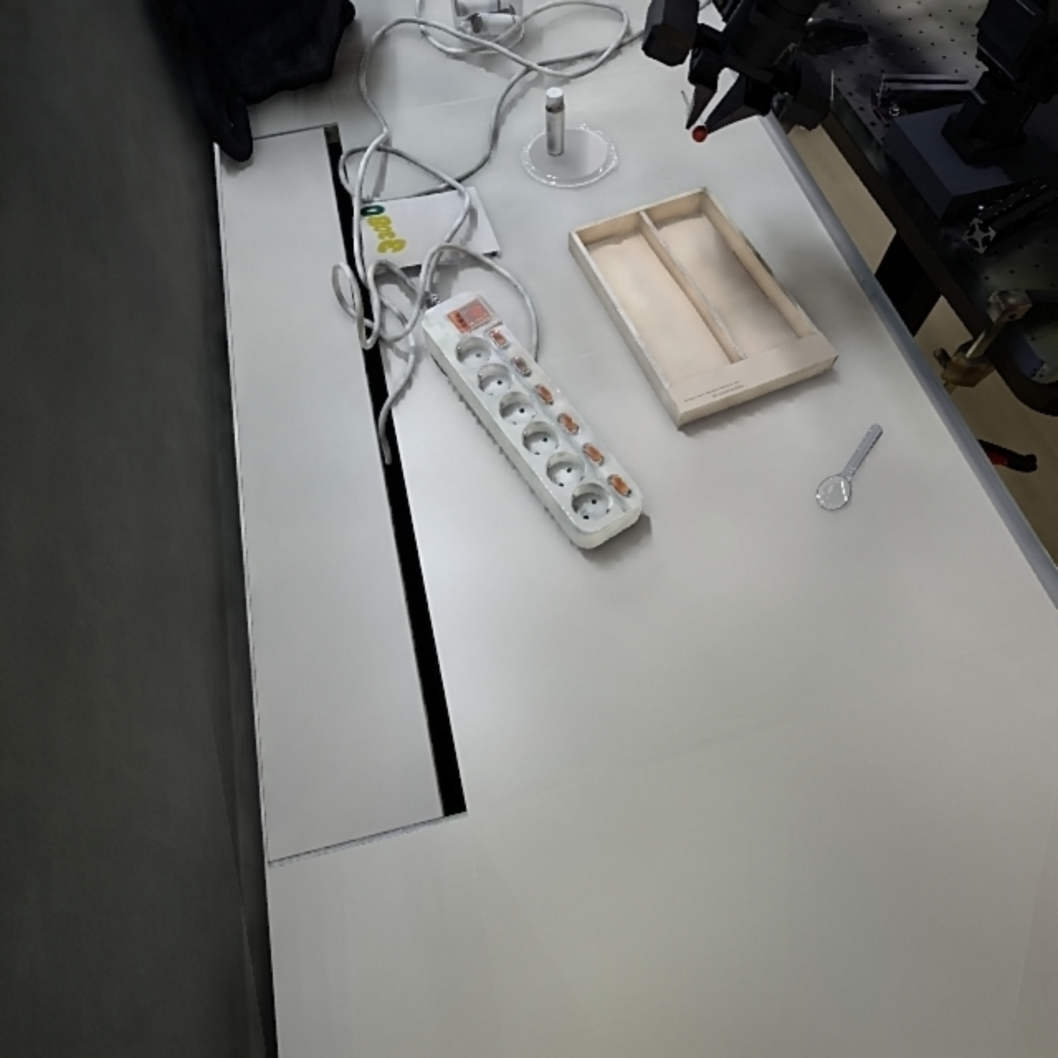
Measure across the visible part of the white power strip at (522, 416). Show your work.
Actual span: about 8.0 cm
Opposite edges: (495, 437), (558, 389)
Span in the image = sqrt((558 - 495)^2 + (437 - 389)^2) = 79 px
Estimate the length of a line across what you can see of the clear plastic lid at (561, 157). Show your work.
Actual span: about 12.2 cm
Opposite edges: (522, 165), (612, 147)
Span in the image = sqrt((612 - 522)^2 + (165 - 147)^2) = 92 px
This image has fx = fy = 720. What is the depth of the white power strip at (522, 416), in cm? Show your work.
Depth = focal length * actual span / span in the image = 720 * 8.0 / 79 = 72.9 cm
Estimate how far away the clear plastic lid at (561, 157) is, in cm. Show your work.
Depth = focal length * actual span / span in the image = 720 * 12.2 / 92 = 95.5 cm
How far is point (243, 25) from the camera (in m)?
0.91
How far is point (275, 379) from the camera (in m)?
0.79
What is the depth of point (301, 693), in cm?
63.4
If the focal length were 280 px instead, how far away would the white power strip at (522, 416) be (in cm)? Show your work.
Depth = focal length * actual span / span in the image = 280 * 8.0 / 79 = 28.4 cm
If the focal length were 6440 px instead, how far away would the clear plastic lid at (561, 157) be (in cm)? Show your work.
Depth = focal length * actual span / span in the image = 6440 * 12.2 / 92 = 854.0 cm
